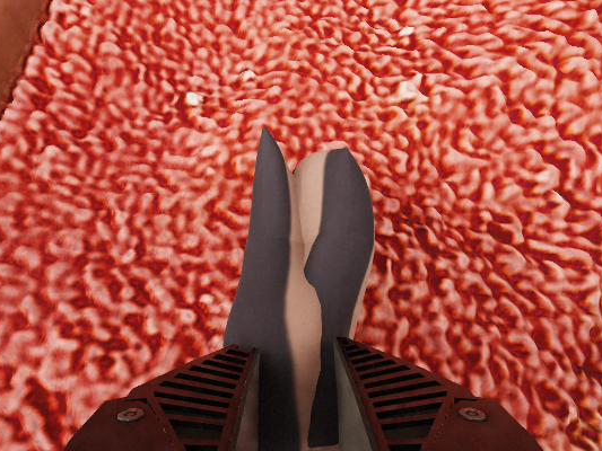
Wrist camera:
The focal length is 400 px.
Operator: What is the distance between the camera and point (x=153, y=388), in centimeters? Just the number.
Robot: 9
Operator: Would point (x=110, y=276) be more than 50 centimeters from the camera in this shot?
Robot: no
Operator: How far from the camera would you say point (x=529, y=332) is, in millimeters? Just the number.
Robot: 200
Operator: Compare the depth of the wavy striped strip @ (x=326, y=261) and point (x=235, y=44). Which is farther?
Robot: point (x=235, y=44)
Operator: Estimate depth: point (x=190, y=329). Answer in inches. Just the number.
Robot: 8
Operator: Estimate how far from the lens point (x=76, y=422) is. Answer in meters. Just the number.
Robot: 0.18
